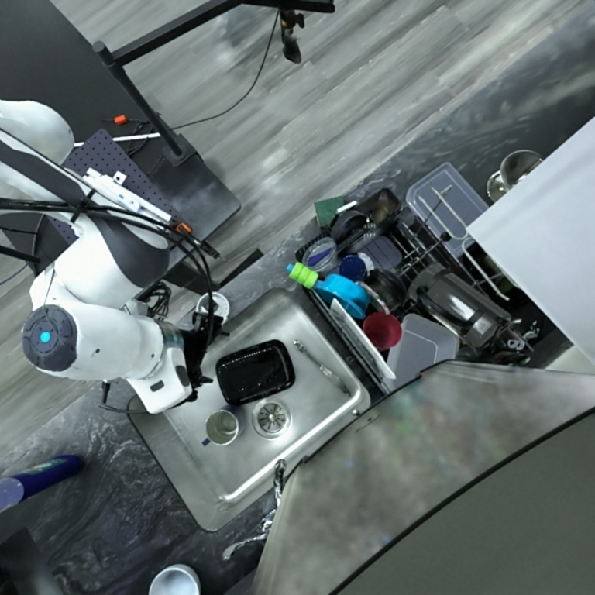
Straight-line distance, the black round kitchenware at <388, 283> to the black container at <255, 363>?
47.6 centimeters
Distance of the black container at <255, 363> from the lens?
98.4 centimeters
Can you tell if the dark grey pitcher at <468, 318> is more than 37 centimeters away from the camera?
yes
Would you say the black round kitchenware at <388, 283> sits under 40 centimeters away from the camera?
no
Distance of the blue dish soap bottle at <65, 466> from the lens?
82.6 centimeters
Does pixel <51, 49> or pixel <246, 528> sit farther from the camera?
pixel <51, 49>
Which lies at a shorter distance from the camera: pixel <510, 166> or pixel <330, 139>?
pixel <510, 166>
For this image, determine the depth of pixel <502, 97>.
94.2 centimeters
